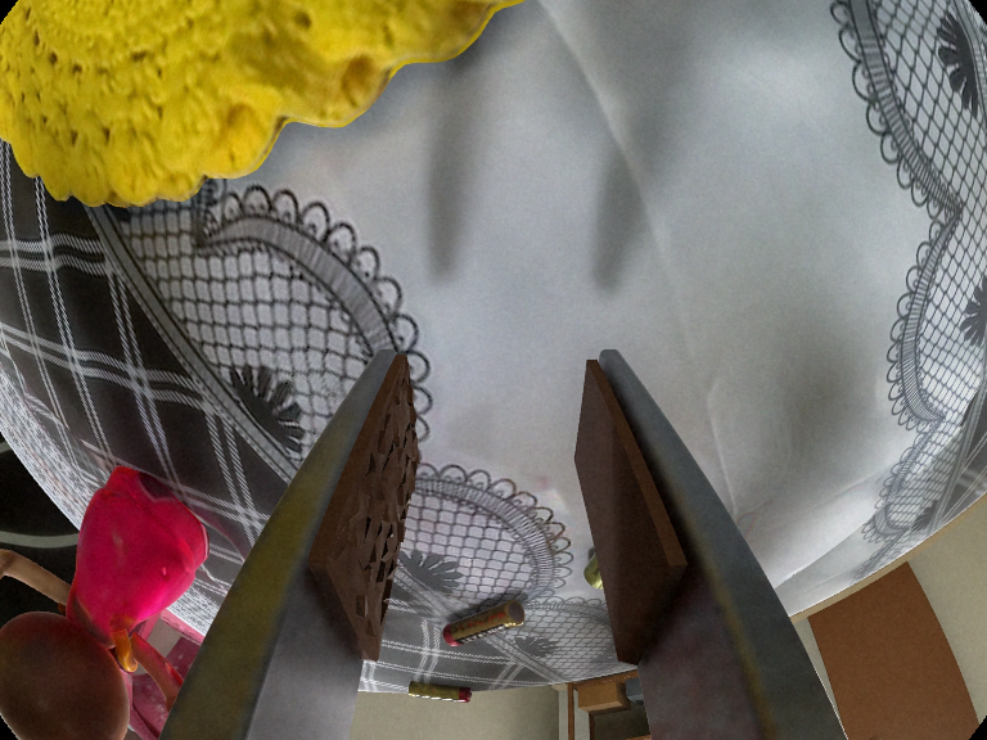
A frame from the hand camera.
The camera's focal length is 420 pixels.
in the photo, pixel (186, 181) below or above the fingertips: above
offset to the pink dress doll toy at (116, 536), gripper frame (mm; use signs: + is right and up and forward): (-180, -84, +7)
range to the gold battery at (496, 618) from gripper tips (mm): 139
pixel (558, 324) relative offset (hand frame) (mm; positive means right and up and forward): (+16, +7, +30)
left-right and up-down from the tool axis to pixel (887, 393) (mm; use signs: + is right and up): (+151, -13)
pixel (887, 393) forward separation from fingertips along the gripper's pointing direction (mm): 22
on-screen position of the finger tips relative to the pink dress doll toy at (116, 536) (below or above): above
